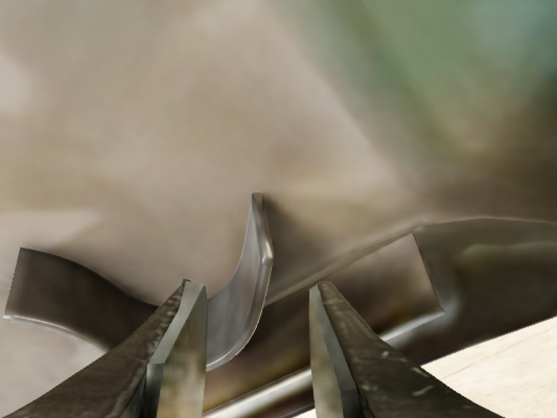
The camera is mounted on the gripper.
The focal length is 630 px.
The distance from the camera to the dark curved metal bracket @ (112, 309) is 0.159 m.
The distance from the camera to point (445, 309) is 0.144 m.
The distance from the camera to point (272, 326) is 0.167 m.
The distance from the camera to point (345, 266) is 0.165 m.
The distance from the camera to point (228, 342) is 0.159 m.
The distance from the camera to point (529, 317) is 0.131 m.
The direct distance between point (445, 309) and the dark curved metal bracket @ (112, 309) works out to 0.082 m.
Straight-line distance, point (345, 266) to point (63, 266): 0.072 m.
